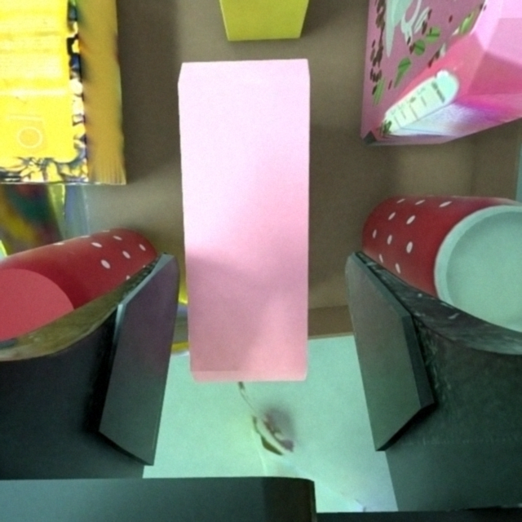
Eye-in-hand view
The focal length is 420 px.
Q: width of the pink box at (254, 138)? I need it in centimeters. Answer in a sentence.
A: It's about 4.5cm across.
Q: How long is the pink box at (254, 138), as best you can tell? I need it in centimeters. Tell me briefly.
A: Somewhere around 11.7cm.
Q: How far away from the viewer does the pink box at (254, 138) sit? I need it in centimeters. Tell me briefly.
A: Maybe 14.4cm.
